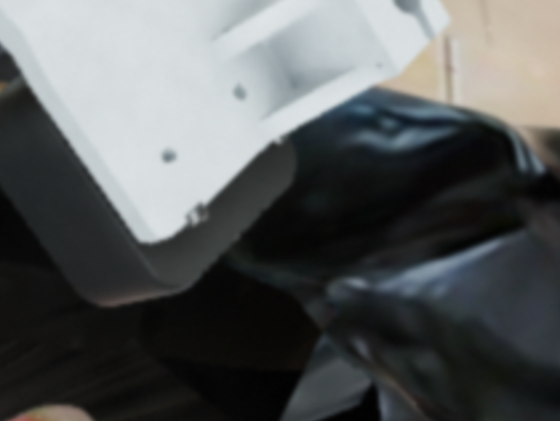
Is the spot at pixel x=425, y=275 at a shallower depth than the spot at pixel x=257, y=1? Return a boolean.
False
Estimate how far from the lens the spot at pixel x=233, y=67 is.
~0.252 m.
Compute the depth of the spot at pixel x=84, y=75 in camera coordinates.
~0.231 m.
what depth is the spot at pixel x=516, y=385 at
~0.391 m.
